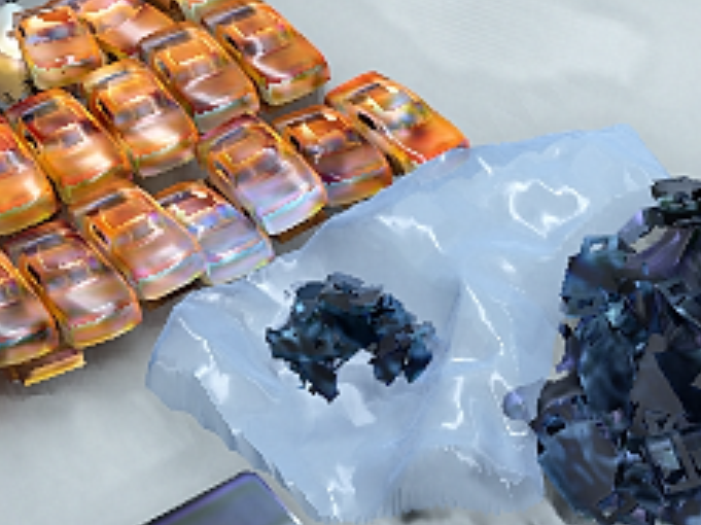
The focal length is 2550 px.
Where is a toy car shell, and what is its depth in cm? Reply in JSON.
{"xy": [245, 137], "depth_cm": 189.9}
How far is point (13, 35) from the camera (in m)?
2.095
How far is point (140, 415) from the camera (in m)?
1.761
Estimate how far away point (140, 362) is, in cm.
180.2
